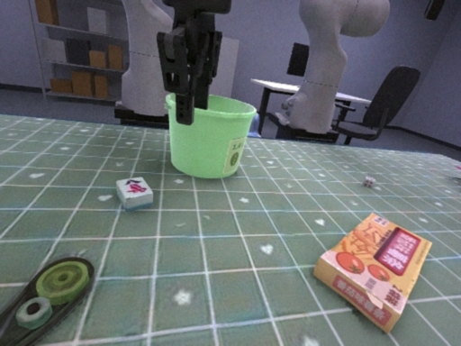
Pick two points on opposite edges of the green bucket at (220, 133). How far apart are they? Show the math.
Real span ≈ 12.3 cm
Edge pixels: (169, 130), (244, 142)
Span in pixels = √((244 − 169)² + (142 − 130)²) = 76 px
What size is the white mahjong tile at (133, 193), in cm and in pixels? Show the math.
Real span ≈ 4.2 cm
Edge pixels: (118, 197), (151, 189)
Span in pixels = √((151 − 118)² + (197 − 189)²) = 34 px
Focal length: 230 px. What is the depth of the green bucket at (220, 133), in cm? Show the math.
Depth = focal length × real span ÷ span in pixels = 230 × 12.3 ÷ 76 = 37.2 cm
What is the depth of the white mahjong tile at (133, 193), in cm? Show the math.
Depth = focal length × real span ÷ span in pixels = 230 × 4.2 ÷ 34 = 28.4 cm
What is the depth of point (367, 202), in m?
0.399
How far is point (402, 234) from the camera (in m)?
0.281
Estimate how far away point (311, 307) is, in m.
0.203
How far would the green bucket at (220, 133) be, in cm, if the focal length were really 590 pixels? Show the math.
Depth = focal length × real span ÷ span in pixels = 590 × 12.3 ÷ 76 = 95.5 cm
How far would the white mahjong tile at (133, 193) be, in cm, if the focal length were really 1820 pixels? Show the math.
Depth = focal length × real span ÷ span in pixels = 1820 × 4.2 ÷ 34 = 224.8 cm
